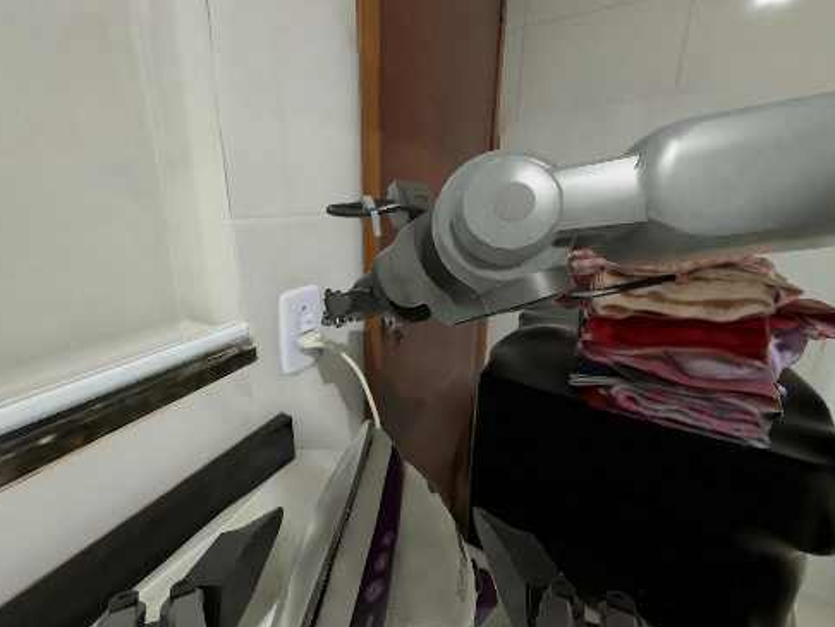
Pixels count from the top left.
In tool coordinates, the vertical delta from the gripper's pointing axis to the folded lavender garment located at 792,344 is 0.072 meters up.
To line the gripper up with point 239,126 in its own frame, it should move 0.157 meters left and 0.306 meters up.
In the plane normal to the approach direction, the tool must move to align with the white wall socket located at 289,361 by 0.132 meters left and 0.042 meters up.
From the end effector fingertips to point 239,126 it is 0.383 meters.
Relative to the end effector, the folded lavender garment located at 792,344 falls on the right.
